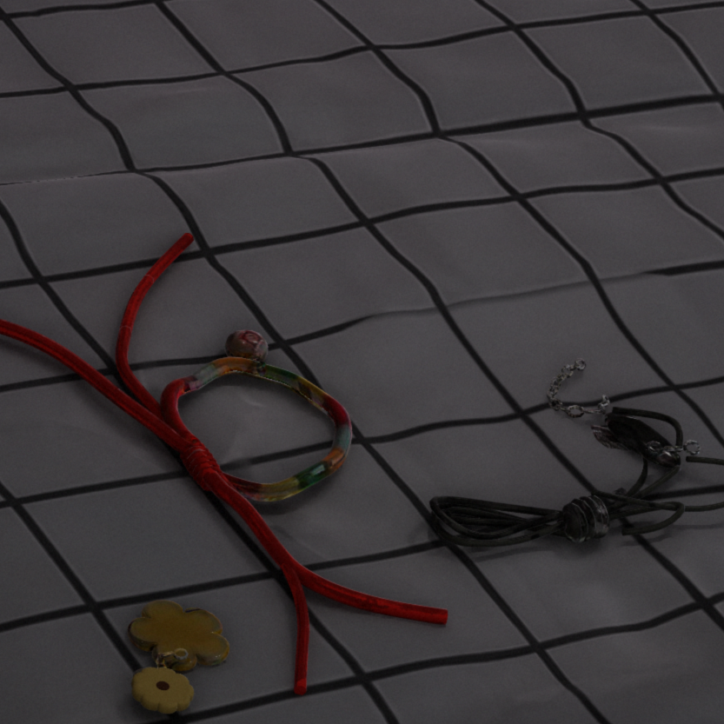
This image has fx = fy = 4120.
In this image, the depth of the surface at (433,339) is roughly 100.6 cm.
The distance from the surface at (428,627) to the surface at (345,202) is 16.6 cm.
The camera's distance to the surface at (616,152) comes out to 109.6 cm.
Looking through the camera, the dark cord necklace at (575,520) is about 94.9 cm away.
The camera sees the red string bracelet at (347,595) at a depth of 91.1 cm.
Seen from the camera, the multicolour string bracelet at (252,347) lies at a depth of 98.1 cm.
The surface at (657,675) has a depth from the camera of 91.8 cm.
